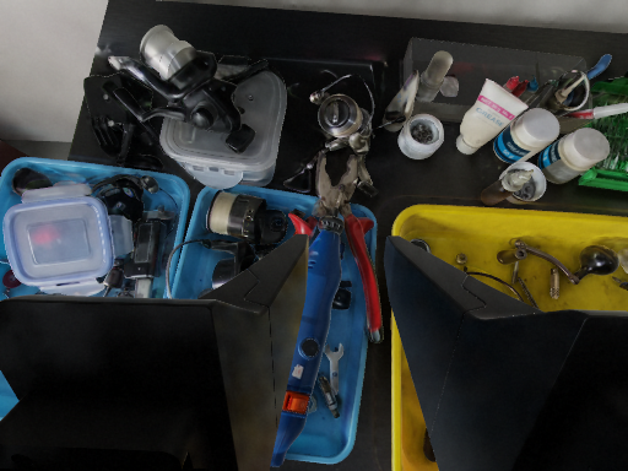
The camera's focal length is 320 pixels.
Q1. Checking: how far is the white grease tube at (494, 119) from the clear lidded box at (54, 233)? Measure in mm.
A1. about 467 millimetres

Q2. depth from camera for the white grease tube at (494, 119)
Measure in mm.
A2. about 352 millimetres

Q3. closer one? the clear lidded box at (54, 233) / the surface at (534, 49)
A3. the clear lidded box at (54, 233)

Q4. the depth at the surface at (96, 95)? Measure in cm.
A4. about 38.1 centimetres

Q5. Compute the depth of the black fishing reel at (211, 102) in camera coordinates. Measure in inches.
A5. about 11.3 inches

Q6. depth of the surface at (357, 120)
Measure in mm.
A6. about 319 millimetres

